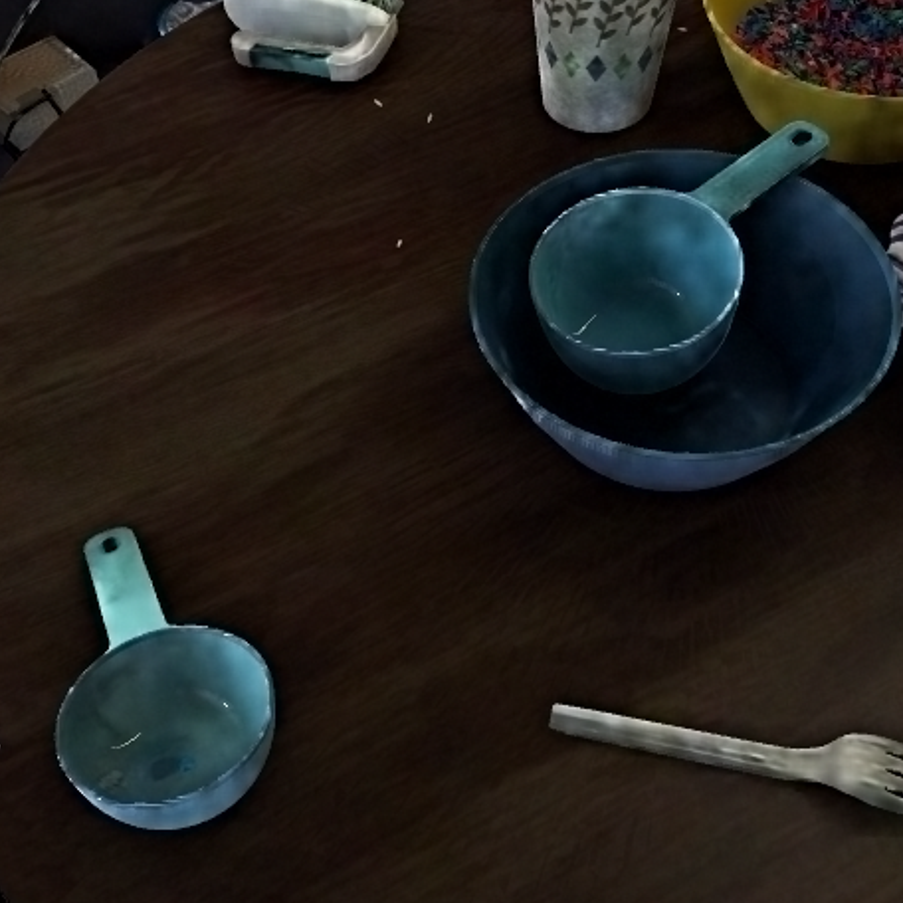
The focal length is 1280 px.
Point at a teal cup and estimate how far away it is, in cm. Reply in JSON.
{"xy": [678, 286], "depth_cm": 59.7}
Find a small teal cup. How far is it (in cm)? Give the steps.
Location: (147, 751)
Edge pixels: (85, 669), (274, 701)
Size in pixels = sqrt((274 - 85)**2 + (701 - 669)**2) = 192 px
Physical size ~ 7.4 cm
Distance from the camera = focal length * physical size / size in pixels = 1280 * 7.4 / 192 = 49.3 cm
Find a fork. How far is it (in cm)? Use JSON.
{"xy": [862, 771], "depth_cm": 45.4}
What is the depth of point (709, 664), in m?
0.500
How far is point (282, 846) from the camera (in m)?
0.470
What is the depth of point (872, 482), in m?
0.545
